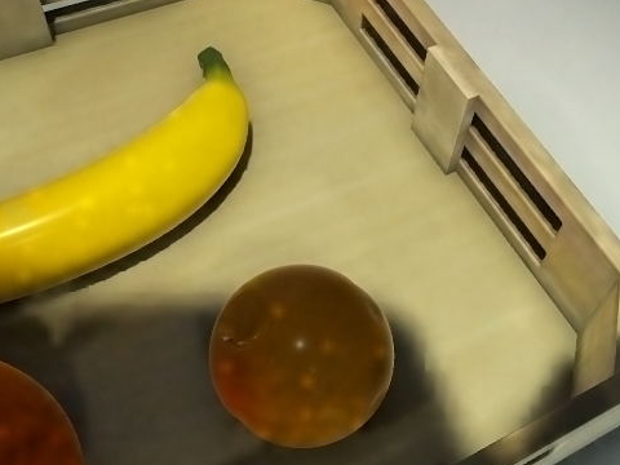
Measured point to point, the round fruit at <295, 337> and the yellow banana at <52, 249> are 10.0 cm apart.
Edge to edge, the round fruit at <295, 337> spans 5.9 cm.
